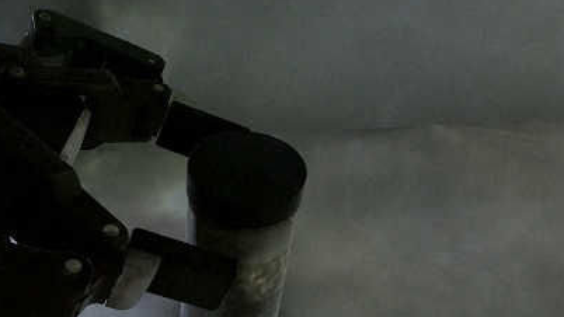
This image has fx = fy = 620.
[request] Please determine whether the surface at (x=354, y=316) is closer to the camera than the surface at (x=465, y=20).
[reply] yes
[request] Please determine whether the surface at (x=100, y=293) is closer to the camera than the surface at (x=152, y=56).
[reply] yes
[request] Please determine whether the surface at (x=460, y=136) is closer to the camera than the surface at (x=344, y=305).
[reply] no
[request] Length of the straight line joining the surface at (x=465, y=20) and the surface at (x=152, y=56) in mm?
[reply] 212
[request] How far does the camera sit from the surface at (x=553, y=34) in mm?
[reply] 415
